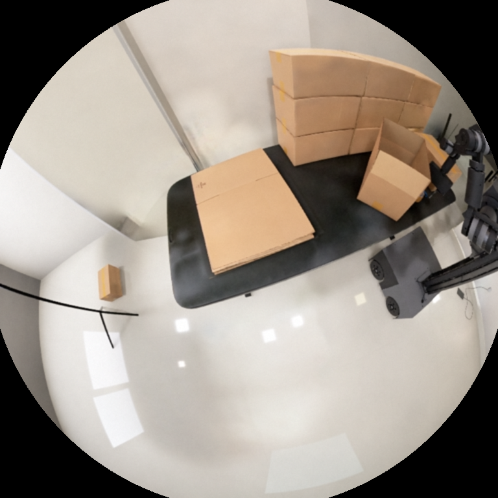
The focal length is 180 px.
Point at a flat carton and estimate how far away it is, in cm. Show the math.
Pixel: (248, 190)
Endpoints: (200, 222), (289, 189)
Apparent size = sqrt((289 - 200)**2 + (222 - 189)**2) = 95 px
Physical size ~ 44.0 cm
Depth = focal length * physical size / apparent size = 180 * 44.0 / 95 = 83.4 cm
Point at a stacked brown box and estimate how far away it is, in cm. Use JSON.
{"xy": [336, 113], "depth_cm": 59.3}
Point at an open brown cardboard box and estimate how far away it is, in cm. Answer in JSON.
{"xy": [391, 187], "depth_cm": 54.7}
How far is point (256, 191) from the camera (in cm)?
81.3
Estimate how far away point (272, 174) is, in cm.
83.7
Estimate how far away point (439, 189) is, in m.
0.483
